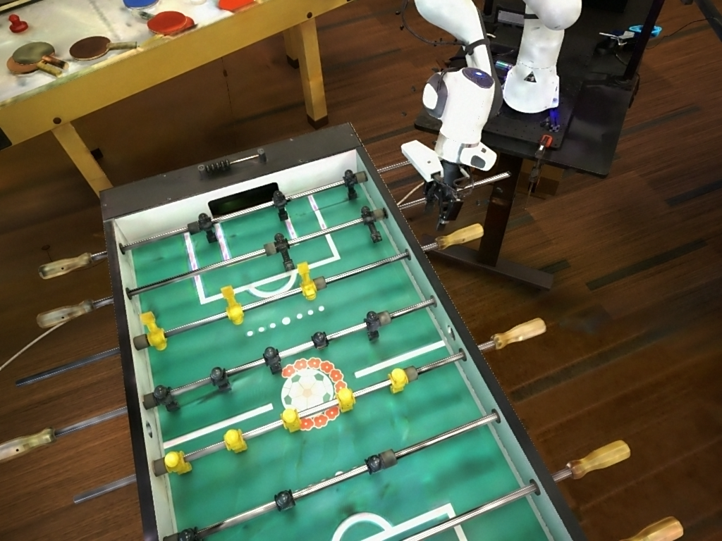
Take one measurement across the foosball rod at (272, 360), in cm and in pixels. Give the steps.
Physical span ≈ 67.5 cm
Edges: (143, 405), (434, 304)
Span in pixels = √((434 − 143)² + (405 − 304)²) = 308 px
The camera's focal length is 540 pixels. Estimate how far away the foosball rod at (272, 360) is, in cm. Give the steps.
Distance = focal length × physical span ÷ span in pixels = 540 × 67.5 ÷ 308 = 118.3 cm
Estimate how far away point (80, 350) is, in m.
2.172
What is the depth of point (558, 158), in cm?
159.2
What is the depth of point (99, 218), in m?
2.579
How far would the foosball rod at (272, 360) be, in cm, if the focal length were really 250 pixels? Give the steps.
Distance = focal length × physical span ÷ span in pixels = 250 × 67.5 ÷ 308 = 54.8 cm
